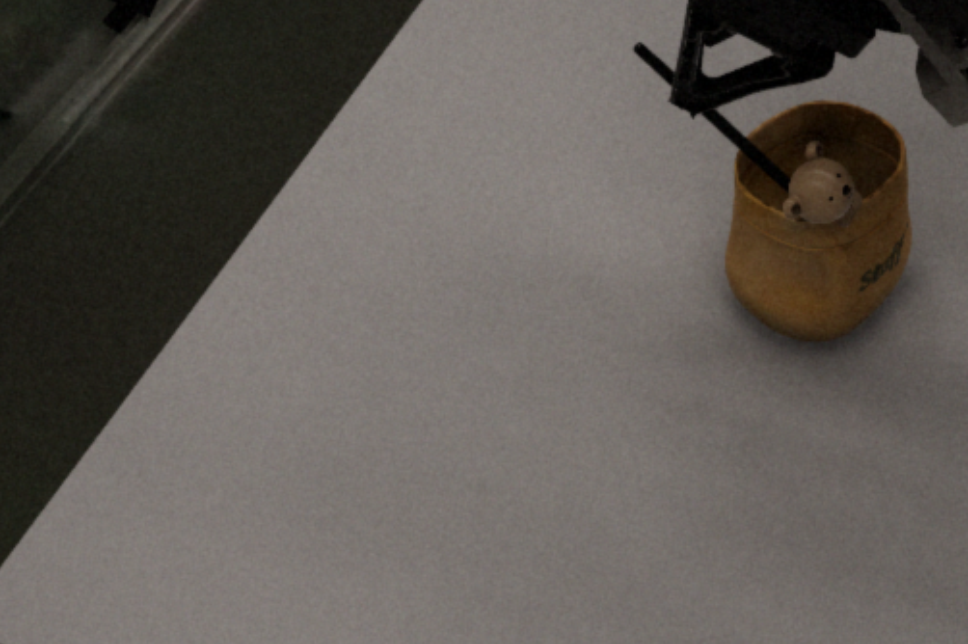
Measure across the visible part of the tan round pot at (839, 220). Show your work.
Actual size ≈ 10.9 cm
Edge pixels: (808, 341), (833, 102)
Apparent size = √((833 - 808)² + (341 - 102)²) = 240 px
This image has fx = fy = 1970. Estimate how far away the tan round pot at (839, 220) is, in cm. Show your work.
Distance from the camera = focal length × actual size / apparent size = 1970 × 10.9 / 240 = 89.5 cm
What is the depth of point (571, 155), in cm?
101.6
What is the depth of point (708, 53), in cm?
105.5
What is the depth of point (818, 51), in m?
0.78
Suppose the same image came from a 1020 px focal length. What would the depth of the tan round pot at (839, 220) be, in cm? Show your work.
Distance from the camera = focal length × actual size / apparent size = 1020 × 10.9 / 240 = 46.3 cm
